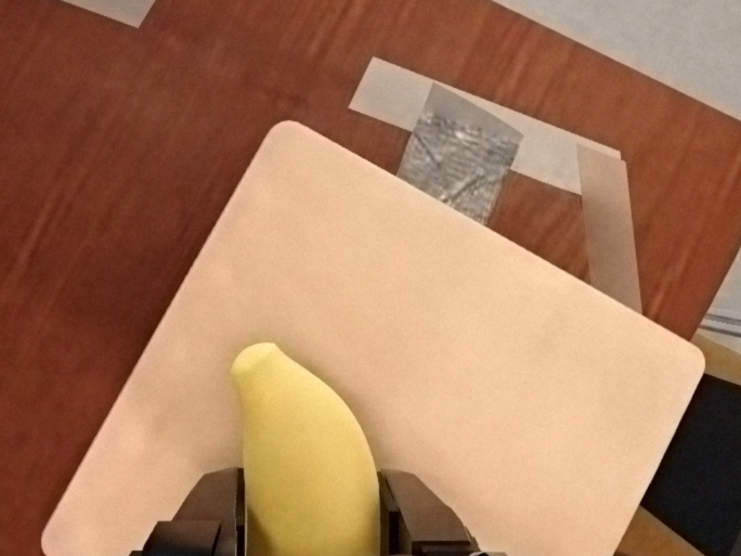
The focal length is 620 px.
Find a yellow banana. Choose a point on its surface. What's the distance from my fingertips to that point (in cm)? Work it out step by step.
Where the fingertips would meet: pixel (309, 507), depth ~ 16.7 cm
Yellow banana: pixel (332, 503), depth ~ 13.8 cm
Ahead = object depth - fingertip depth = 13.8 - 16.7 = -2.9 cm
Right of the fingertips ~ 0.5 cm
Down from the fingertips ~ -1.5 cm
Total distance = sqrt(ahead**2 + right**2 + down**2) = sqrt((-2.9)**2 + 0.5**2 + (-1.5)**2) = 3.3 cm
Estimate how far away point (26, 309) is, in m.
0.284
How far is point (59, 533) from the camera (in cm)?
18.2
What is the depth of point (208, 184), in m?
0.288
